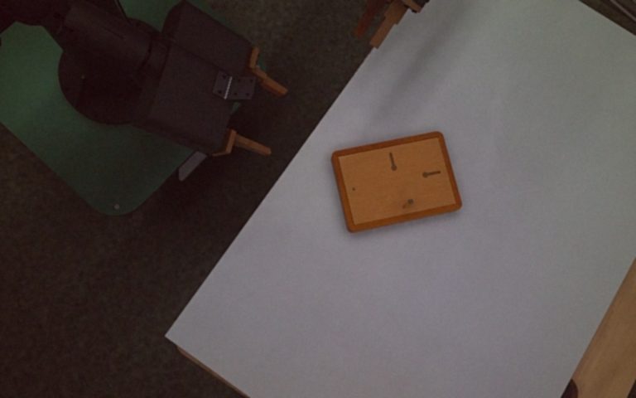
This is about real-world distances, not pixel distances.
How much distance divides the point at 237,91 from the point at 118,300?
2.974 feet

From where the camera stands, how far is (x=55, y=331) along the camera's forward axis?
1.298m

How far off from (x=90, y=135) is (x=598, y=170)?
978mm

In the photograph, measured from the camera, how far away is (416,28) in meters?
0.862

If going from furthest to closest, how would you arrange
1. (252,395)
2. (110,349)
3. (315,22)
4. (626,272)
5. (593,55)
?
(315,22) > (110,349) > (593,55) > (626,272) > (252,395)

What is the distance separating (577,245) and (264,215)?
465mm

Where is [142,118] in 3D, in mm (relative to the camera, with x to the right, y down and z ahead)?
(-180, -83, 558)

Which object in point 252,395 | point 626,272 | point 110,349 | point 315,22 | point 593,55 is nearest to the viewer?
point 252,395

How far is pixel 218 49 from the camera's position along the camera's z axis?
599 millimetres

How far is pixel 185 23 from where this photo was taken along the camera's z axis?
1.882ft

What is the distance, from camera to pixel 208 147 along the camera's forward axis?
59.5 centimetres

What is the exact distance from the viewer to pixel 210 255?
1.360 metres

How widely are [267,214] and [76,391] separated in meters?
0.817

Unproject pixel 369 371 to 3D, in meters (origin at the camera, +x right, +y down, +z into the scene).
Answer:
(0.071, 0.238, 0.748)

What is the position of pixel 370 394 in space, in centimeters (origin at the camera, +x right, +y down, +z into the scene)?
(7.2, 26.6, 74.2)

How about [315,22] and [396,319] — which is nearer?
[396,319]

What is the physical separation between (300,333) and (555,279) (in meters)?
0.379

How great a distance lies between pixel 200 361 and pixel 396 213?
1.109 ft

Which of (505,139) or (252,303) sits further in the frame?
(505,139)

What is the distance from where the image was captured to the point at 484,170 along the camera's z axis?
32.28 inches

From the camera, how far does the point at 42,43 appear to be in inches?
47.16

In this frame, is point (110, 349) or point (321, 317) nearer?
point (321, 317)

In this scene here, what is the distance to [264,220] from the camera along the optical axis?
0.782m
